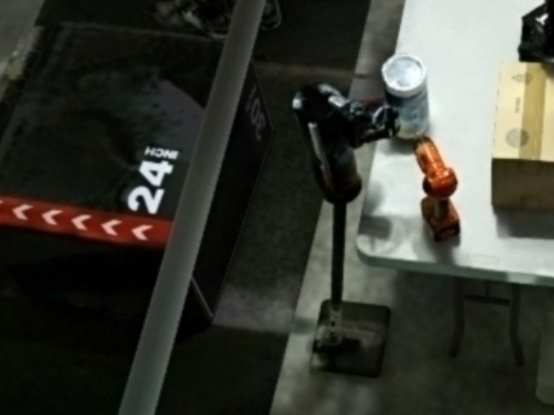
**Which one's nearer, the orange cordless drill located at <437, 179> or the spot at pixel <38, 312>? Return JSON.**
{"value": "orange cordless drill located at <437, 179>"}

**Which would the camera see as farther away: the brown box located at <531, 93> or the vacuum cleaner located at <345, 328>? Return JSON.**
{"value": "vacuum cleaner"}

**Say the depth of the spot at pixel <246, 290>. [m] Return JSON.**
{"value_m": 3.67}

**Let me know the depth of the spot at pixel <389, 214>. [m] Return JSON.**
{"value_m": 2.75}

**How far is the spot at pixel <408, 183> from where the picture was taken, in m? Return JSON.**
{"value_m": 2.78}

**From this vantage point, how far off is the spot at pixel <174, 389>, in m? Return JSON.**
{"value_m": 3.53}

